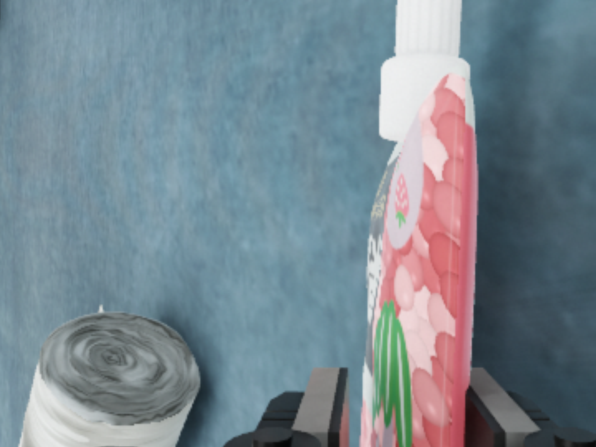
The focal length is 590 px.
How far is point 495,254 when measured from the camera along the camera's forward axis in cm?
14.6

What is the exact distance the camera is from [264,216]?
0.231 metres

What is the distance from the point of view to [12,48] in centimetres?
53.8

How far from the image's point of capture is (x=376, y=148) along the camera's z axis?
7.10 inches

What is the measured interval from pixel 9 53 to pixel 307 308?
0.459m

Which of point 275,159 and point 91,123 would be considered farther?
point 91,123

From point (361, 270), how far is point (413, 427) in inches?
3.72

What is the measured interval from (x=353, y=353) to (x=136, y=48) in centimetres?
21.7

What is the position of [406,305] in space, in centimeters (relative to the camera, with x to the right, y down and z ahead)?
(1.8, 1.4, 9.7)

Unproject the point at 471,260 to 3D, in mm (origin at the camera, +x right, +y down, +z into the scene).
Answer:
(28, 6, 92)

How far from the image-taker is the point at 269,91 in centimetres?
22.7

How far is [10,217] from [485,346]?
512mm

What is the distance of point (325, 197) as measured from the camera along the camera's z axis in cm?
20.1

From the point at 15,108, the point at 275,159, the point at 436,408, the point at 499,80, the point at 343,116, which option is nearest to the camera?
the point at 436,408

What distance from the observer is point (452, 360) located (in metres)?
0.087

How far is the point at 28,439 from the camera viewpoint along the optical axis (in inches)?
10.22

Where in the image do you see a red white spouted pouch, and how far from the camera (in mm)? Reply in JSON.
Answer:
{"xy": [394, 427], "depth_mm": 99}

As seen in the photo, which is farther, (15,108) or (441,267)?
(15,108)
